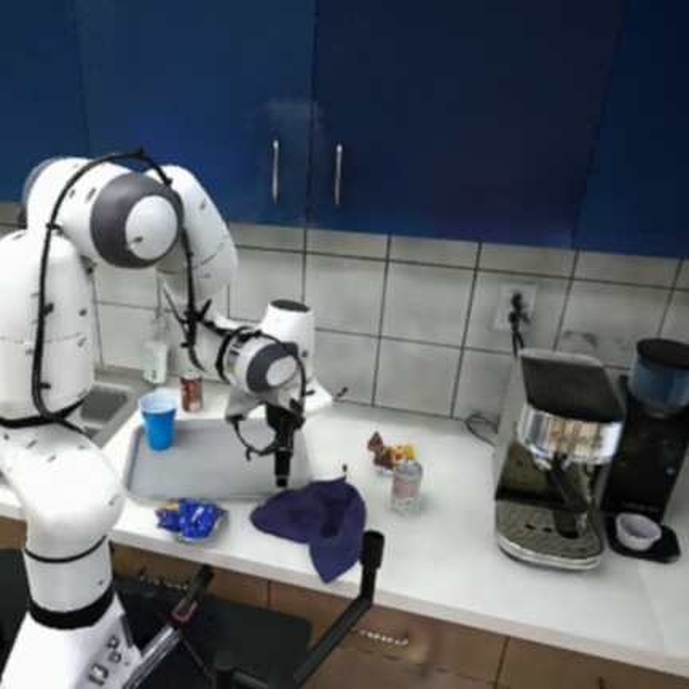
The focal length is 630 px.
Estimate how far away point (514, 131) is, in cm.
98.4
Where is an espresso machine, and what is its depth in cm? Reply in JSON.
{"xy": [584, 397], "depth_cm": 112.0}
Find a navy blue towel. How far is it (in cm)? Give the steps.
Pixel: (340, 503)
Opposite edges: (297, 543), (354, 486)
Apparent span = √((354 - 297)² + (543 - 486)²) = 81 px
Real span ≈ 15.6 cm
Depth = focal length × real span / apparent span = 630 × 15.6 / 81 = 121.3 cm
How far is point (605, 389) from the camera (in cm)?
115.0
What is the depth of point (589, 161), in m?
0.971
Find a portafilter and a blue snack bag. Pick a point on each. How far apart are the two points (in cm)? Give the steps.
Portafilter: at (566, 485), depth ≈ 105.6 cm
Blue snack bag: at (187, 517), depth ≈ 120.4 cm
Offset across the image ≈ 66.1 cm
Depth offset = 120.4 - 105.6 = 14.8 cm
Distance = √(offset across the image² + depth offset²) = √(66.1² + 14.8²) = 67.7 cm
